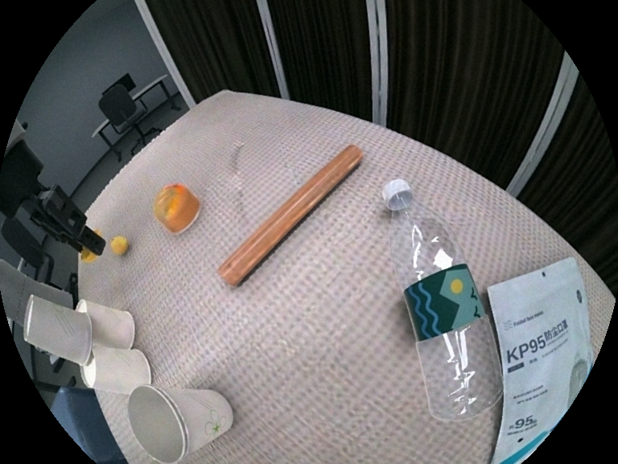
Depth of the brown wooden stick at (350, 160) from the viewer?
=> about 270 millimetres
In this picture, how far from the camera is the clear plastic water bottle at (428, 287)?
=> about 138 millimetres
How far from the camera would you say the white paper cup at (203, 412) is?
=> about 119 millimetres
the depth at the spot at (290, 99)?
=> about 855 millimetres
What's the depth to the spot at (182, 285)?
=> about 247 millimetres
